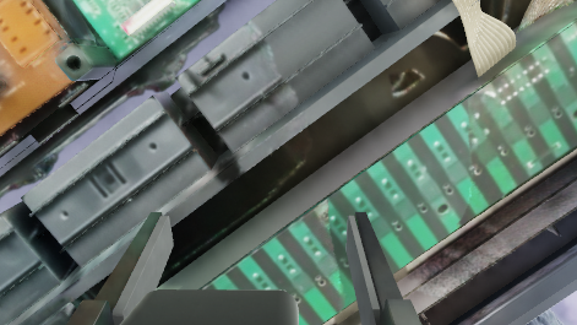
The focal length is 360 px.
closest to lens, the point at (115,218) or the point at (165,318) ... the point at (165,318)
camera range to the point at (197,131) ... 18.1 centimetres
true distance the point at (71,298) to the point at (165,318) ... 14.5 centimetres
